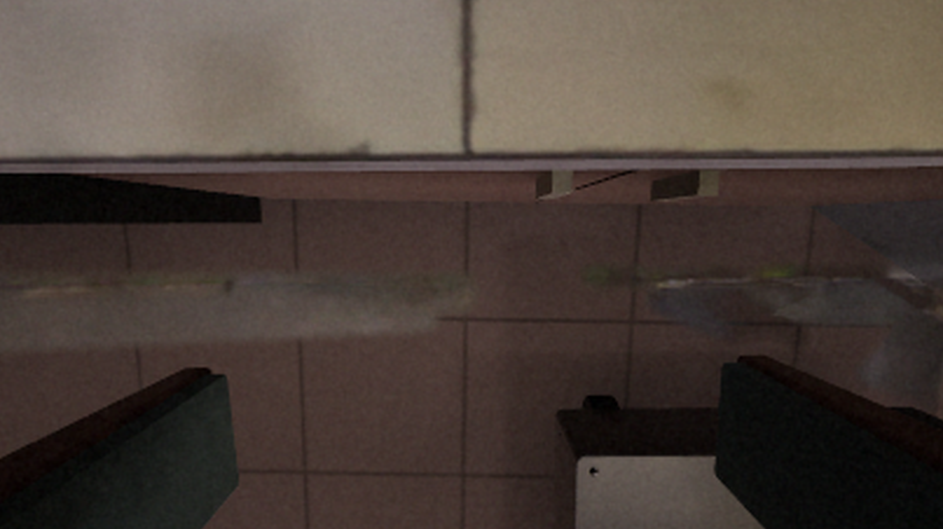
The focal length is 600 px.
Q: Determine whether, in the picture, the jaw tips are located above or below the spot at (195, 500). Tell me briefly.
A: In the picture, the jaw tips are above the spot at (195, 500).
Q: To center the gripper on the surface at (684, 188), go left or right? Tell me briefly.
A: That's right.
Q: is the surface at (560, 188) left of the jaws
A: No.
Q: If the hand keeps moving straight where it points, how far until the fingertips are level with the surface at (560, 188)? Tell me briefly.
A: Approx. 27.6 centimetres.
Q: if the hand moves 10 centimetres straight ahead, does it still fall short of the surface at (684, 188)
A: Yes.
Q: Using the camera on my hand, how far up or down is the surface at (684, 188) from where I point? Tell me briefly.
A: The surface at (684, 188) is 4.7 centimetres up.
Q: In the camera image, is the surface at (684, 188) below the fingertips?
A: No.
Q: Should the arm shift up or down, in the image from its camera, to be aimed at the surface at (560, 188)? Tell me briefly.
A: Up, in its own frame.
